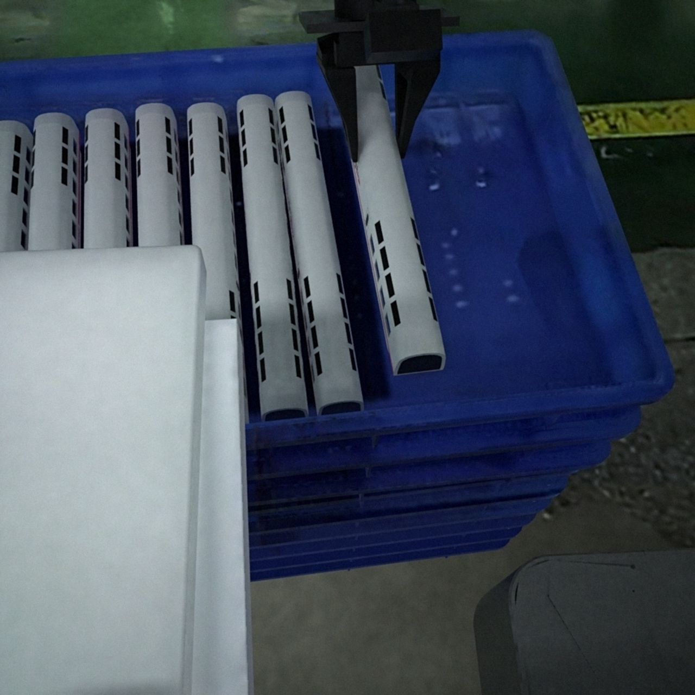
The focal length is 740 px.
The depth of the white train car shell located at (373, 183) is 53.4 cm.
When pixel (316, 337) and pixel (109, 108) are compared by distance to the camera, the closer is pixel (316, 337).
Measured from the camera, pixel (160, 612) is 20.2 cm away.
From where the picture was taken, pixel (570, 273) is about 62.1 cm away.
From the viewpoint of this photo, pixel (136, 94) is 65.4 cm away.
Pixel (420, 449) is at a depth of 54.9 cm.
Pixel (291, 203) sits 60.9 cm from the camera.
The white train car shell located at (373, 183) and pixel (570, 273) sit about 19.8 cm from each other.
